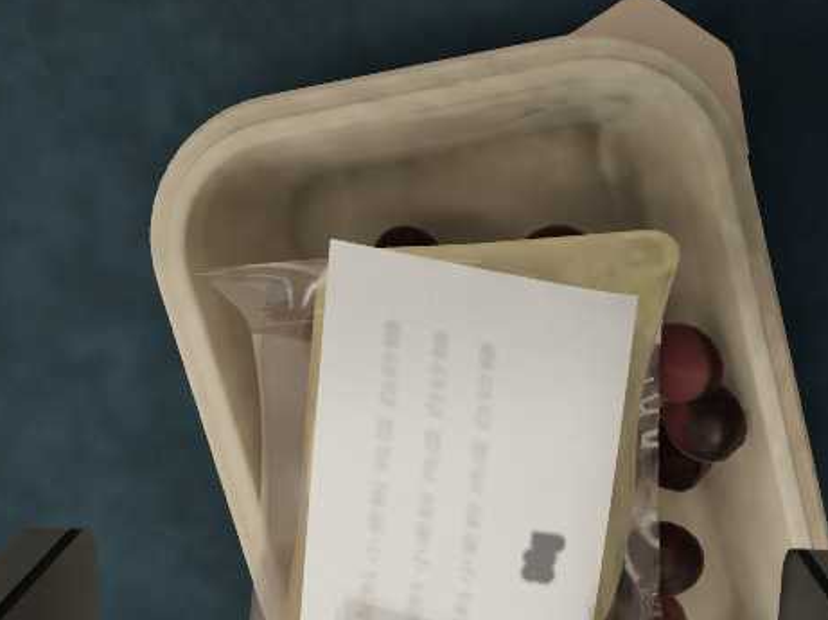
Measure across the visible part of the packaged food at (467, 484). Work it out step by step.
True size ≈ 8.4 cm
Edges: (260, 487), (658, 483)
Size in pixels = √((658 − 260)² + (487 − 483)²) = 398 px
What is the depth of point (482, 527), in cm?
21.0
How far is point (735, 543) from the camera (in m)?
0.29
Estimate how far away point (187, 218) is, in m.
0.24
